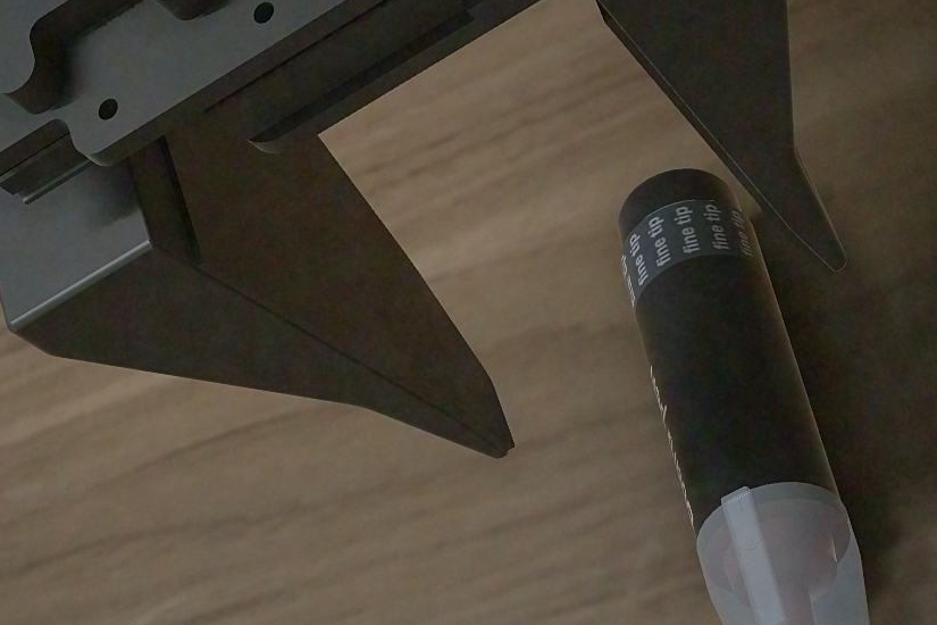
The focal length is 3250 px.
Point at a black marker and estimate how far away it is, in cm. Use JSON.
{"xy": [704, 251], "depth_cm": 44.3}
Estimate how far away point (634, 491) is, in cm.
45.2
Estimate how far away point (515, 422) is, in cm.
47.1
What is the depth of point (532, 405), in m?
0.47
